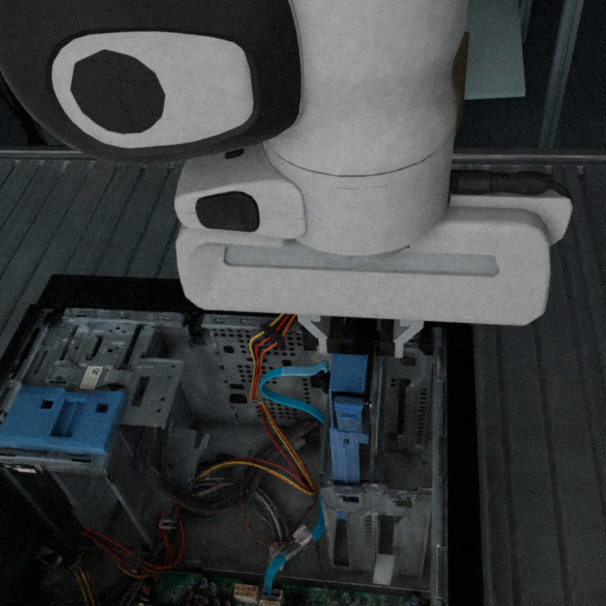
Question: Let me know the depth of the point at column 495, row 359. Give it in mm.
Answer: 698 mm

Question: Distance from camera to the point at column 2, row 161: does it exceed 440 mm?
Answer: yes

Question: the depth at the point at column 116, row 202, in mm?
Answer: 927 mm

Question: Which is the more faraway one, the point at column 236, row 57 or the point at column 306, row 341?
Answer: the point at column 306, row 341

Question: Give me the range from the camera to the point at column 164, row 469. Give it in mm.
Answer: 542 mm

